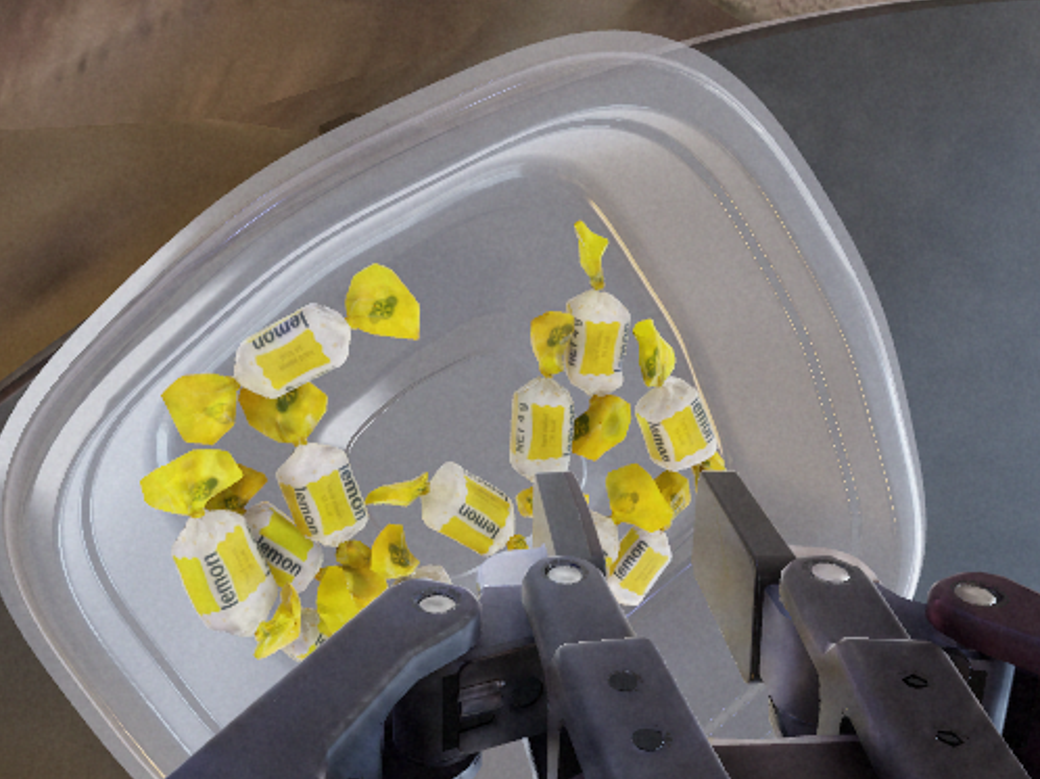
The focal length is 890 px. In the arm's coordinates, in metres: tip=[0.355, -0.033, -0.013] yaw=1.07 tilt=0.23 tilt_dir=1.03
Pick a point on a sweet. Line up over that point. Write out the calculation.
Sweet: pixel (529, 454)
Going straight down, the gripper lands at: (549, 427)
Offset right in the picture ≈ -0.004 m
Offset up in the picture ≈ -0.007 m
Picture right, in the arm's axes = (cos(yaw), sin(yaw)) = (cos(1.07), sin(1.07)) = (0.480, 0.877)
Picture up, in the arm's axes = (-sin(yaw), cos(yaw)) = (-0.877, 0.480)
Move = offset right · picture right + offset up · picture up = -0.004 · (0.480, 0.877) + (-0.007) · (-0.877, 0.480) = (0.004, -0.007) m
Target = tip + move = (0.355, -0.033) + (0.004, -0.007) = (0.359, -0.040) m
Distance to move = √(0.004² + (-0.007)²) = 0.008 m
Lined up to begin with (within 0.02 m)? 0.008 < 0.02, so yes
